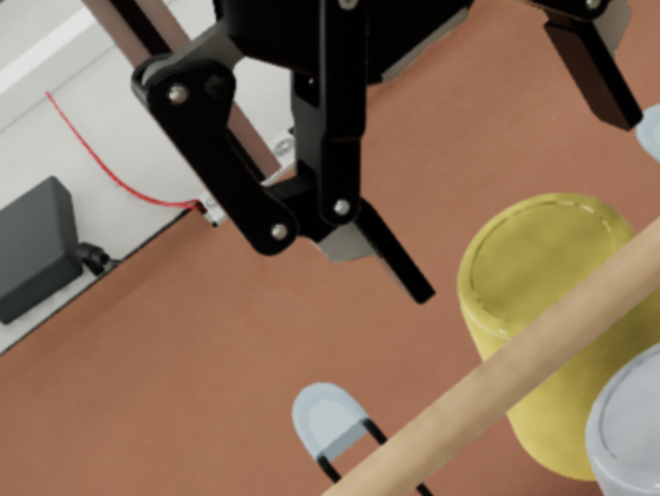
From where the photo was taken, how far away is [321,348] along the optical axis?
2.134 ft

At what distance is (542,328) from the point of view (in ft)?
1.019

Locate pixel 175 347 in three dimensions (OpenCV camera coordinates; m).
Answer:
(-0.097, 0.062, 0.725)

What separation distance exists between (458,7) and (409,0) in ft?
0.048

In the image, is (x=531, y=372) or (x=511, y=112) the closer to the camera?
(x=531, y=372)

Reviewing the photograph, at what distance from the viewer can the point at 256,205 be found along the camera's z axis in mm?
314

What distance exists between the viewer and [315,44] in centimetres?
30.8

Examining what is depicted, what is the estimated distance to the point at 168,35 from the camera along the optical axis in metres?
0.733

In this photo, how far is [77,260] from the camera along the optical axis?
86.7 cm

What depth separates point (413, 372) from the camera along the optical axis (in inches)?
23.57

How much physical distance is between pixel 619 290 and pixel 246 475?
340mm

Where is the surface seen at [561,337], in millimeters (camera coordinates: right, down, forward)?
(62, 24, 309)

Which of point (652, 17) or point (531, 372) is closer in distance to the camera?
point (531, 372)

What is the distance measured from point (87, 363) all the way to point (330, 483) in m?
0.253

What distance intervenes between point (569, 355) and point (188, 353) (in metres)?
0.432

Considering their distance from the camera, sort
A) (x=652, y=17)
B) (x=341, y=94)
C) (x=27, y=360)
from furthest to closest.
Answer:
1. (x=27, y=360)
2. (x=652, y=17)
3. (x=341, y=94)

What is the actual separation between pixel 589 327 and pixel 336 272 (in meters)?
0.390

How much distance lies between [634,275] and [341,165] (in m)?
0.085

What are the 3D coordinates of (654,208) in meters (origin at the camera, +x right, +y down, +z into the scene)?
(0.167, -0.020, 0.592)

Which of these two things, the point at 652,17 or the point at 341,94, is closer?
the point at 341,94

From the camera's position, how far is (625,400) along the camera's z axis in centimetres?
30.8

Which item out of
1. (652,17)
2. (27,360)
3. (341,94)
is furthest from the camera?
(27,360)

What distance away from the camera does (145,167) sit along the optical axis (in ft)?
3.080
